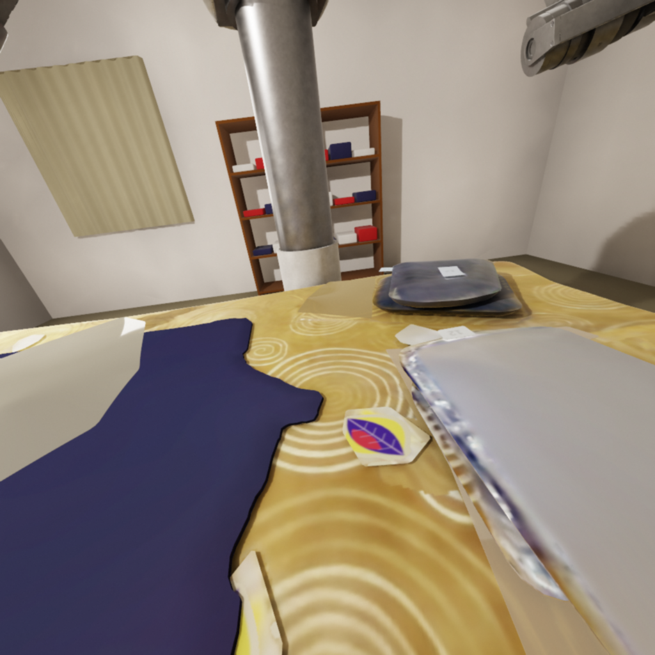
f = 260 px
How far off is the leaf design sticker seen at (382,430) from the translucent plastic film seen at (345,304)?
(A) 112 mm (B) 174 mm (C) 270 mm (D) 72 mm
(C) 270 mm
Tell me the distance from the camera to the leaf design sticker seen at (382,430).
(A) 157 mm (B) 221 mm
(B) 221 mm
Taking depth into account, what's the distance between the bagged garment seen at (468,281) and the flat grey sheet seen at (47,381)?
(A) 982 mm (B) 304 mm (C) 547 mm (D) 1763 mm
(C) 547 mm
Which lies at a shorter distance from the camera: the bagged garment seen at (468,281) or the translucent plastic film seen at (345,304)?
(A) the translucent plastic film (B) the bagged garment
(B) the bagged garment
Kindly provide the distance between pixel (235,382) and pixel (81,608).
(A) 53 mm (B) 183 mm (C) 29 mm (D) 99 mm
(B) 183 mm
